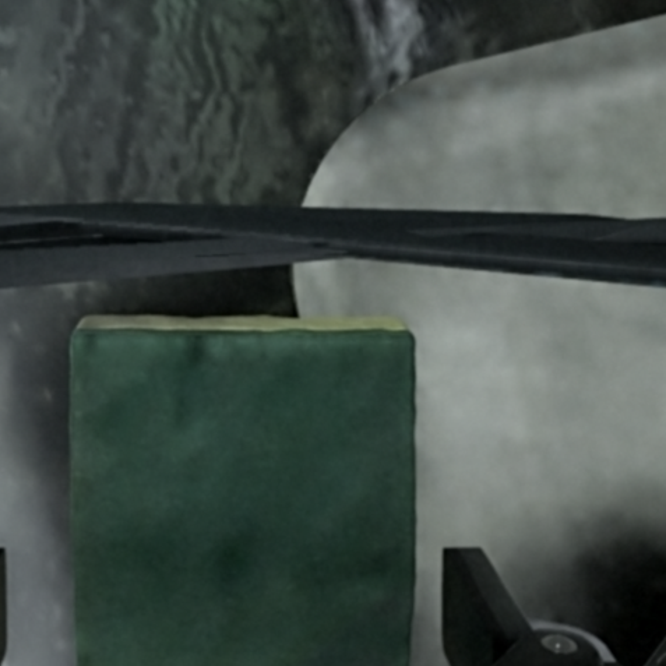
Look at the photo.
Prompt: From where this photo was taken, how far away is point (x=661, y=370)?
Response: Roughly 385 mm.

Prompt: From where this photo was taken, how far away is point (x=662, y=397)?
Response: Roughly 387 mm.

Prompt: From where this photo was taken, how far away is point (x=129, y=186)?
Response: Roughly 206 mm.

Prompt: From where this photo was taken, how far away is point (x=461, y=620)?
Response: Roughly 189 mm.

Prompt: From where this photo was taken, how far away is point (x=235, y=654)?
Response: Roughly 211 mm.

